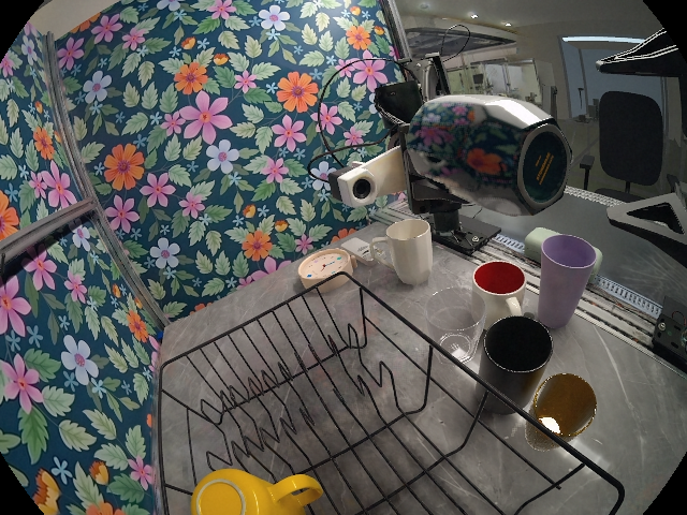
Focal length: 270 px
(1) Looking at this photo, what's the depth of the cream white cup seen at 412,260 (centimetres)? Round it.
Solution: roughly 48 cm
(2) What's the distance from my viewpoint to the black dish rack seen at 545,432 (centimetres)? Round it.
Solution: roughly 14 cm
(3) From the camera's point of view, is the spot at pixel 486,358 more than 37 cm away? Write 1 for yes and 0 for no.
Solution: 0
